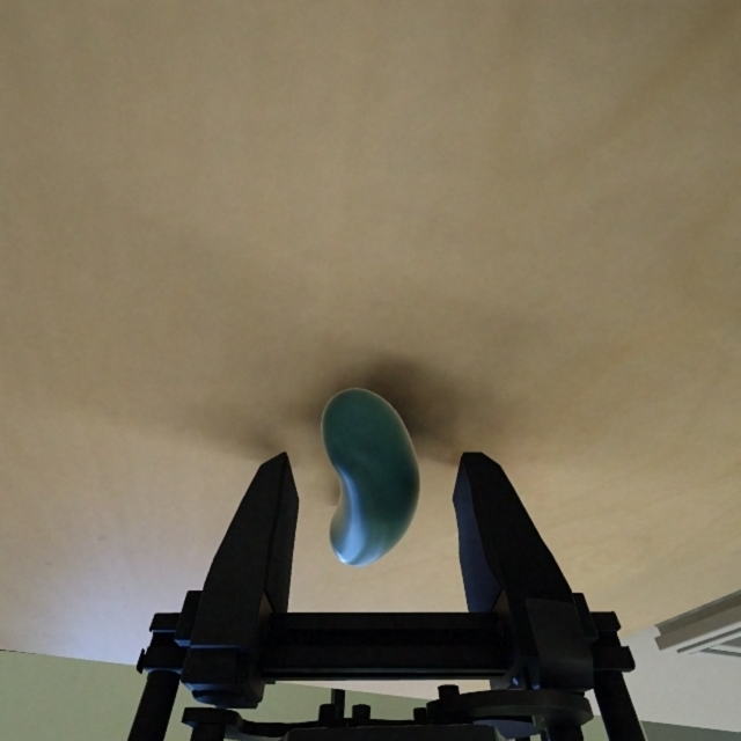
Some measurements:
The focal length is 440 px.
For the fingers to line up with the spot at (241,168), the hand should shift 1 inch left.
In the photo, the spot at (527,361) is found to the right of the gripper.
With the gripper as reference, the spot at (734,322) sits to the right.
